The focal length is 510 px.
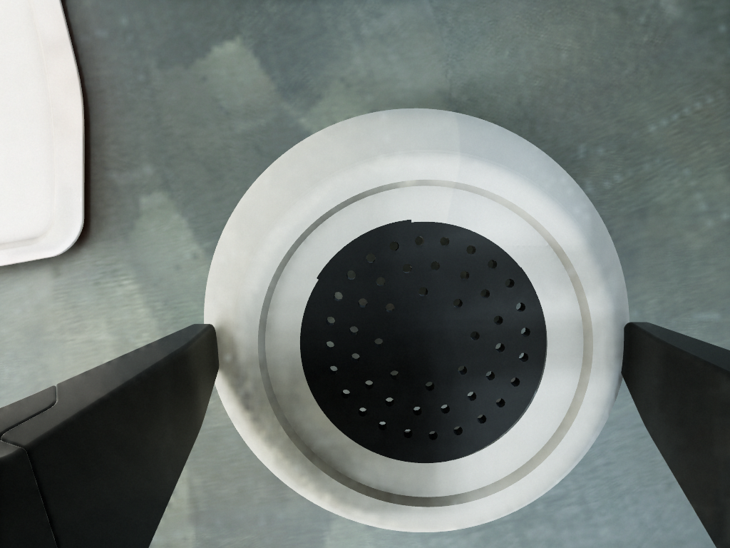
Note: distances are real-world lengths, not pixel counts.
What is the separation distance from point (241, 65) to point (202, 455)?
0.188m

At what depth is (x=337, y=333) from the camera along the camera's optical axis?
0.100 metres

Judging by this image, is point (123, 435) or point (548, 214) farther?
point (548, 214)

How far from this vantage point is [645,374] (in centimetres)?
9.6

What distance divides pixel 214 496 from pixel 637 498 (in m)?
0.195

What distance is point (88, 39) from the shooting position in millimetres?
252

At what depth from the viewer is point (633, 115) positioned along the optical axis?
240 millimetres

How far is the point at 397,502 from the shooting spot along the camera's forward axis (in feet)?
0.329

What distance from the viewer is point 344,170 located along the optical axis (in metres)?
0.098

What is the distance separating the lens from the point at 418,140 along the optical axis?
4.00 inches

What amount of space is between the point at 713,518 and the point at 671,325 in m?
0.178

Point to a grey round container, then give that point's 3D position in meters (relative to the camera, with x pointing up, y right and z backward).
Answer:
(327, 195), at (0.015, -0.007, -0.096)

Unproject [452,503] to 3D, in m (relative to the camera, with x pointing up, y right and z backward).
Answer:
(-0.045, 0.017, -0.100)

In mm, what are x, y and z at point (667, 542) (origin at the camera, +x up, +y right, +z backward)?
(-122, 137, -232)

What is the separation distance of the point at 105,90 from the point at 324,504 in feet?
0.762

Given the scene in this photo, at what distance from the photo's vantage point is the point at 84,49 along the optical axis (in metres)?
0.252

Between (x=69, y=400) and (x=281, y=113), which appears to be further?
(x=281, y=113)

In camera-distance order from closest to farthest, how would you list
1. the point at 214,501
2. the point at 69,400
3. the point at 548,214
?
the point at 69,400 < the point at 548,214 < the point at 214,501
